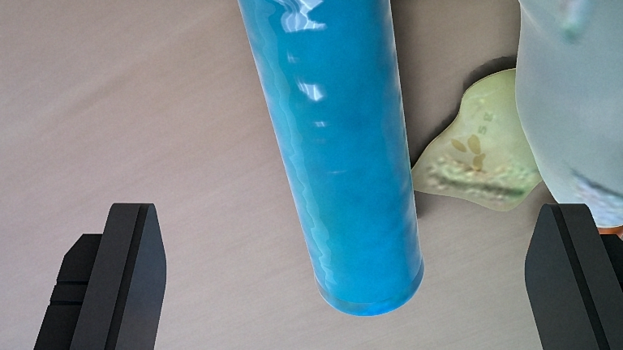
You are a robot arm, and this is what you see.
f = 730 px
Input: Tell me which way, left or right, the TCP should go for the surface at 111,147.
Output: Left
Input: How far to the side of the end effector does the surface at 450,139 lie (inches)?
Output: 1.8 inches to the right
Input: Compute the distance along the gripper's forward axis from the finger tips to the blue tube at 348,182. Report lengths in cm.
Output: 8.4 centimetres
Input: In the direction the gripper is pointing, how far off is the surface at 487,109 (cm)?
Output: 12.1 centimetres
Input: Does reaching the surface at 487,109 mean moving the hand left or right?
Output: Right
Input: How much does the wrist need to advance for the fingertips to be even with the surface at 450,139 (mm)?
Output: 121 millimetres
